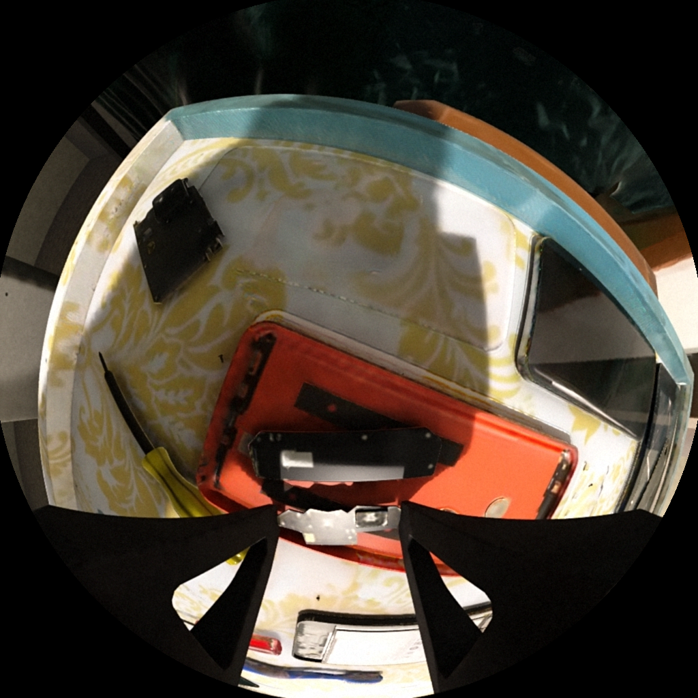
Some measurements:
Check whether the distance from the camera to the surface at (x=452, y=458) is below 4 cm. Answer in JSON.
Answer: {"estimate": false}
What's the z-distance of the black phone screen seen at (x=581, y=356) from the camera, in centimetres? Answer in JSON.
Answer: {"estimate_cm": 8.0}
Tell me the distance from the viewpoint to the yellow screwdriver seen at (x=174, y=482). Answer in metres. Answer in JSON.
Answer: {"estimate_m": 0.072}
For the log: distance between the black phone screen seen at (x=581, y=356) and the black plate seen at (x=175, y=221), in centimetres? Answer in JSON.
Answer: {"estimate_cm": 21.1}
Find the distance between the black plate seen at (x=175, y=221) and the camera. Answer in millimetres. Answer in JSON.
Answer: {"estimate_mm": 90}
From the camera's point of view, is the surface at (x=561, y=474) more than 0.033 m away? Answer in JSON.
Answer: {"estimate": true}
